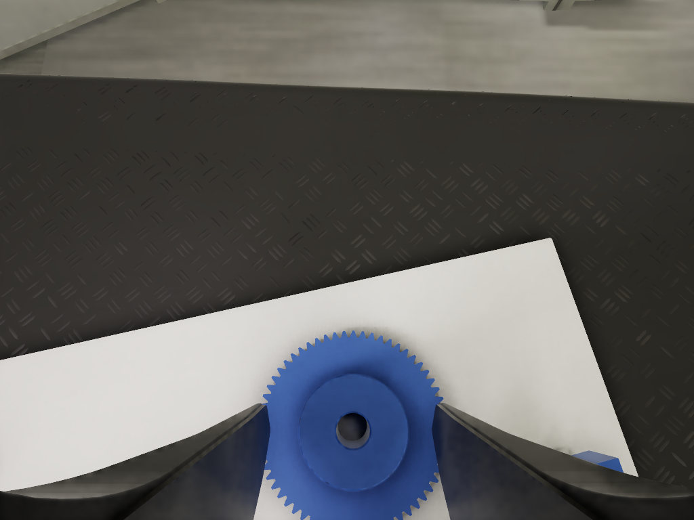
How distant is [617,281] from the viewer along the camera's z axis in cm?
17.6

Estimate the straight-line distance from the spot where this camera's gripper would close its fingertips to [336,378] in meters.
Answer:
0.017

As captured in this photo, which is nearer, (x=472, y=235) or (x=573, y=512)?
(x=573, y=512)

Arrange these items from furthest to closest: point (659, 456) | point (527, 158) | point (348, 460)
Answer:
point (527, 158)
point (659, 456)
point (348, 460)

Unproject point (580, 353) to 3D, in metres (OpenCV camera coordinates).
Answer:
(0.083, 0.034, 0.163)

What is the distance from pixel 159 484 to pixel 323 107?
165 millimetres

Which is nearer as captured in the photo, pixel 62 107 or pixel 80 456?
pixel 80 456

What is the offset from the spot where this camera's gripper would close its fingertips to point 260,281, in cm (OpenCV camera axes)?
(-3.4, -3.5, 5.0)

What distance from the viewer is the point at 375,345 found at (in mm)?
154

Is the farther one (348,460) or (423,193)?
(423,193)

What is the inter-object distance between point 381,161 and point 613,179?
0.313ft

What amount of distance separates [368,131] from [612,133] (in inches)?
4.02

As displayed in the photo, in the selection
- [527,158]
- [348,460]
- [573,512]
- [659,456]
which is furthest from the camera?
[527,158]

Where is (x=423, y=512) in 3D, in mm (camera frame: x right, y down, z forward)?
(25, 83, 150)

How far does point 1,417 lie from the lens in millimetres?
158

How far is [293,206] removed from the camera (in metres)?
0.184

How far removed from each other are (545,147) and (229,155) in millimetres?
132

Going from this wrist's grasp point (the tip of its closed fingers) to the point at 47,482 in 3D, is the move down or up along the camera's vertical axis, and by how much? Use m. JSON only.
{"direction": "down", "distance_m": 0.031}

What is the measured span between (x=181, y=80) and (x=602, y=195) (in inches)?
7.27

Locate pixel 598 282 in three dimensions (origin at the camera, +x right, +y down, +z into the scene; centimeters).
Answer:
(9.7, 0.8, 17.6)

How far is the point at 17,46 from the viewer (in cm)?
103.9

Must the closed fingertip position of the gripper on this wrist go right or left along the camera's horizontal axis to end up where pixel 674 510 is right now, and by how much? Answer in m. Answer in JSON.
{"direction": "right", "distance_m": 0.027}

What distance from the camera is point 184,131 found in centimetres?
19.3

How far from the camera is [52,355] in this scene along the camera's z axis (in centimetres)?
16.3

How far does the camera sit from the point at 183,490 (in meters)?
0.066

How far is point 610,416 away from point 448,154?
0.114 metres

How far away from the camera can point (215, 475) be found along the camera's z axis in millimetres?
80
